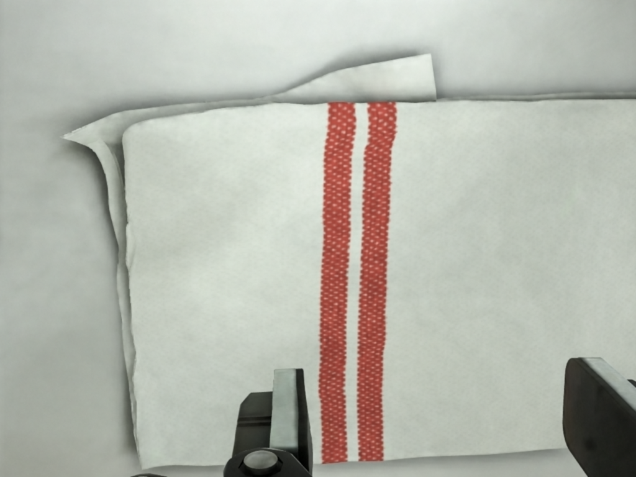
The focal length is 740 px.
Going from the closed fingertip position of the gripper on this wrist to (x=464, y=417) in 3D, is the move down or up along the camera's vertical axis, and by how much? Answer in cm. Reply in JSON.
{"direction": "down", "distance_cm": 3.4}

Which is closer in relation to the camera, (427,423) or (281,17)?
(281,17)

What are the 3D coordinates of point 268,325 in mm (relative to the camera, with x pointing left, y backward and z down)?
(19, -274, 32)

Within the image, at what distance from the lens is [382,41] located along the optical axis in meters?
0.26

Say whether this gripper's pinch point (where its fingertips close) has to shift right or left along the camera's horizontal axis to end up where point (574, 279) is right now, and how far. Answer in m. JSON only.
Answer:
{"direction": "right", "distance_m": 0.070}

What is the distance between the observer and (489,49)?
26.3cm

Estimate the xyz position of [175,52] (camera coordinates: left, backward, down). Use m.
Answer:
(0.049, -0.251, -0.064)

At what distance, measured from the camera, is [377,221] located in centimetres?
26.6

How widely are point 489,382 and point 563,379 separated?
28 millimetres

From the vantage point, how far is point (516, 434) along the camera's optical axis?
28.8 cm

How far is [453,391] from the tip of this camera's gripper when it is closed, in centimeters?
12.0

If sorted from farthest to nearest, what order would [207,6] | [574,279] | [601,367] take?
[574,279], [207,6], [601,367]

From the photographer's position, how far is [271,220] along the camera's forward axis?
25.7 centimetres

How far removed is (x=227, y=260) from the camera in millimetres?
262

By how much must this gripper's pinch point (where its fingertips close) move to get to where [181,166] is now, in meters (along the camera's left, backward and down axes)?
(0.070, -0.069, -0.059)

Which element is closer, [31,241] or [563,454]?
[31,241]

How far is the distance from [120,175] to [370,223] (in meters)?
0.09

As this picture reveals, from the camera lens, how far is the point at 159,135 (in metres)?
0.23

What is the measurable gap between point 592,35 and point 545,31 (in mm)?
18

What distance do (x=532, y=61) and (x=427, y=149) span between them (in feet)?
0.17

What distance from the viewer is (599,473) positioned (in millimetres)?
147

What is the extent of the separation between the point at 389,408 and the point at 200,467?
0.255 feet

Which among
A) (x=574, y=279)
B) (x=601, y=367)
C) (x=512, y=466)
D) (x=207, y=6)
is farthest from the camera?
(x=512, y=466)

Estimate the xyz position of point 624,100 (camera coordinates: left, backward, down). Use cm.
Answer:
(-11.0, -26.3, -4.9)

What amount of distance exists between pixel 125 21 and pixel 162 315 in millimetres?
103

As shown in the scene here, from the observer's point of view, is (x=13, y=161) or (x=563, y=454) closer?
(x=13, y=161)

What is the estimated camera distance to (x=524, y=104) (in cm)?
26.1
